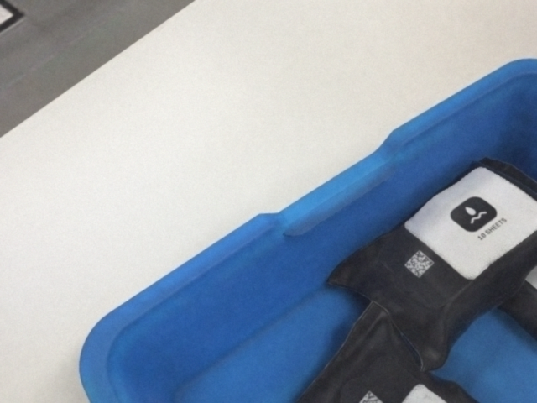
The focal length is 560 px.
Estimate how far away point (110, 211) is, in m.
0.387
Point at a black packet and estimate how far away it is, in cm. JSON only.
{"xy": [432, 303], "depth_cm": 30.4}
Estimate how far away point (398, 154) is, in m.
0.314
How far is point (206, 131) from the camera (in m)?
0.420
